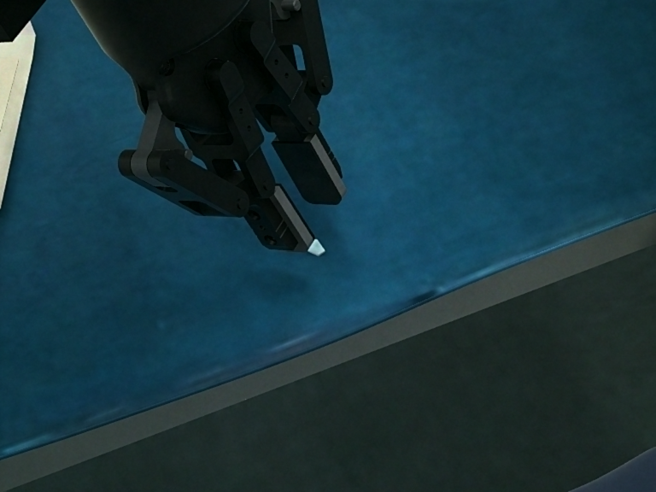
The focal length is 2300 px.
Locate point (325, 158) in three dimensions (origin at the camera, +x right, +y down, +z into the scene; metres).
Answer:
(-0.001, -0.039, 1.032)

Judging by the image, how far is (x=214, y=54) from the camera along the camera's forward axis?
0.972m

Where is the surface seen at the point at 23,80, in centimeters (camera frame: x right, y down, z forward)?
(-15.2, -8.3, 114.8)

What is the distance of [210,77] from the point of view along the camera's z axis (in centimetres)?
96.5

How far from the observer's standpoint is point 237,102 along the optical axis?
3.200ft

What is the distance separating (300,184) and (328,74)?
54mm

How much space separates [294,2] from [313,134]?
0.196ft

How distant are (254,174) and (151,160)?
0.060 metres

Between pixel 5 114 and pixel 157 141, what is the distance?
0.654 ft

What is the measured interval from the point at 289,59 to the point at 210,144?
0.226 feet

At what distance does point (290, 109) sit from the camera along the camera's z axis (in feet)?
3.314

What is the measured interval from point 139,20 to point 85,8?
0.082ft

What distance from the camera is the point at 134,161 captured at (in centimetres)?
95.6

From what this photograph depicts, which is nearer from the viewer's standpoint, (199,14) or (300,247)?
(199,14)

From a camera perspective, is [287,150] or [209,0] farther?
[287,150]

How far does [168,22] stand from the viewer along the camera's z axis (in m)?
0.931

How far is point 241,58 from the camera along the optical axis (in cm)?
98.5

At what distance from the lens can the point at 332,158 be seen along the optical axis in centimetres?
104.3

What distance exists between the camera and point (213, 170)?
1.003m

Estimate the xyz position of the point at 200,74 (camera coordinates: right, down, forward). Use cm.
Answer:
(-5.4, -7.2, 96.5)
